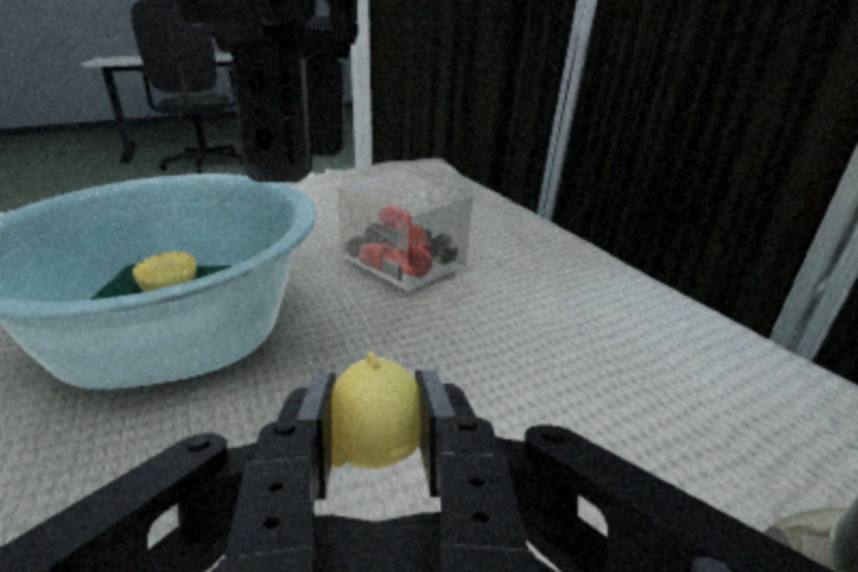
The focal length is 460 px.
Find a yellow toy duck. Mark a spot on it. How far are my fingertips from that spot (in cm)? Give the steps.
Where the fingertips would meet: pixel (376, 408), depth ~ 14.8 cm
Yellow toy duck: pixel (362, 403), depth ~ 13.2 cm
Forward = object depth - fingertip depth = 13.2 - 14.8 = -1.6 cm
Right of the fingertips ~ -0.4 cm
Down from the fingertips ~ -0.6 cm
Straight-line distance = sqrt(forward**2 + right**2 + down**2) = sqrt((-1.6)**2 + (-0.4)**2 + (-0.6)**2) = 1.8 cm
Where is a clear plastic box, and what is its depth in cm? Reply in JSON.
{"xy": [401, 228], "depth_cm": 40.8}
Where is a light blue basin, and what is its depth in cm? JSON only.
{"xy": [18, 264], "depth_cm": 36.4}
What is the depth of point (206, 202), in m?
0.464
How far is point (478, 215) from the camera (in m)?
0.607
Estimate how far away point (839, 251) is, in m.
0.517
